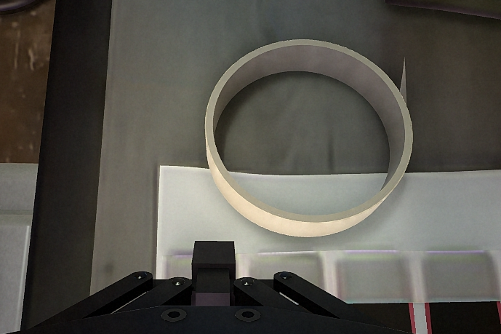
the cream masking tape roll at (367, 81)_width (cm)	8
